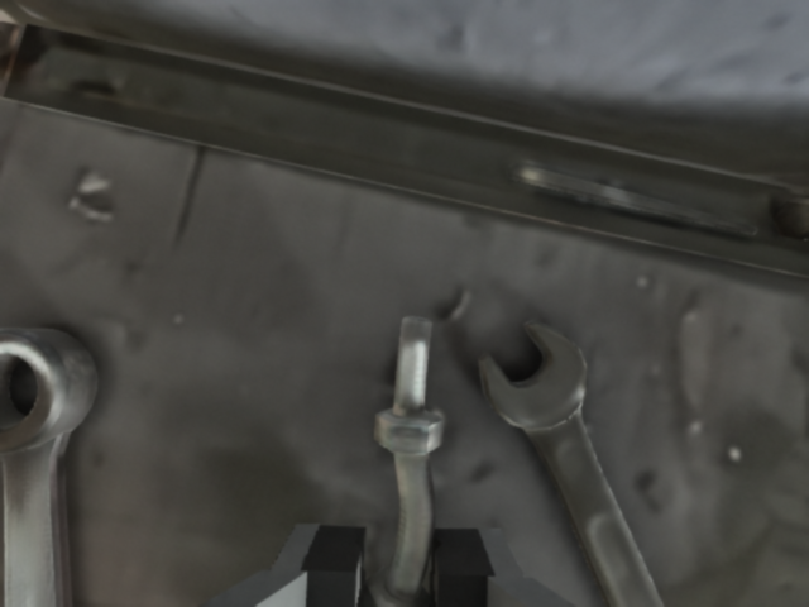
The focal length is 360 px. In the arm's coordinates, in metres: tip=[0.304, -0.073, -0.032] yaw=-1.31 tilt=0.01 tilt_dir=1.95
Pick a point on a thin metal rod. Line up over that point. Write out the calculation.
Thin metal rod: pixel (560, 182)
Where the gripper would land: (399, 510)
Offset right in the picture ≈ 0.051 m
Offset up in the picture ≈ 0.100 m
Picture right, in the arm's axes = (cos(yaw), sin(yaw)) = (cos(-1.31), sin(-1.31)) = (0.258, -0.966)
Picture up, in the arm's axes = (-sin(yaw), cos(yaw)) = (0.966, 0.258)
Move = offset right × picture right + offset up × picture up = 0.051 × (0.258, -0.966) + 0.100 × (0.966, 0.258) = (0.110, -0.023) m
New position = tip + move = (0.304, -0.073) + (0.110, -0.023) = (0.414, -0.096) m
Distance to move = √(0.110² + (-0.023)²) = 0.112 m
Lined up to begin with (within 0.02 m)? 0.112 ≥ 0.02, so no
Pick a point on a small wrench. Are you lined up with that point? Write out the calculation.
Small wrench: pixel (613, 549)
Where the gripper would land: (399, 510)
Offset right in the picture ≈ 0.054 m
Offset up in the picture ≈ -0.005 m
Picture right, in the arm's axes = (cos(yaw), sin(yaw)) = (cos(-1.31), sin(-1.31)) = (0.258, -0.966)
Picture up, in the arm's axes = (-sin(yaw), cos(yaw)) = (0.966, 0.258)
Move = offset right × picture right + offset up × picture up = 0.054 × (0.258, -0.966) + (-0.005) × (0.966, 0.258) = (0.009, -0.053) m
New position = tip + move = (0.304, -0.073) + (0.009, -0.053) = (0.313, -0.126) m
Distance to move = √(0.009² + (-0.053)²) = 0.054 m
Lined up (within 0.02 m)? 0.054 ≥ 0.02, so no
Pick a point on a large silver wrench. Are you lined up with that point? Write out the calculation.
Large silver wrench: pixel (30, 457)
Where the gripper would land: (399, 510)
Offset right in the picture ≈ -0.096 m
Offset up in the picture ≈ 0.013 m
Picture right, in the arm's axes = (cos(yaw), sin(yaw)) = (cos(-1.31), sin(-1.31)) = (0.258, -0.966)
Picture up, in the arm's axes = (-sin(yaw), cos(yaw)) = (0.966, 0.258)
Move = offset right × picture right + offset up × picture up = -0.096 × (0.258, -0.966) + 0.013 × (0.966, 0.258) = (-0.012, 0.096) m
New position = tip + move = (0.304, -0.073) + (-0.012, 0.096) = (0.292, 0.023) m
Distance to move = √((-0.012)² + 0.096²) = 0.097 m
Lined up (within 0.02 m)? 0.097 ≥ 0.02, so no
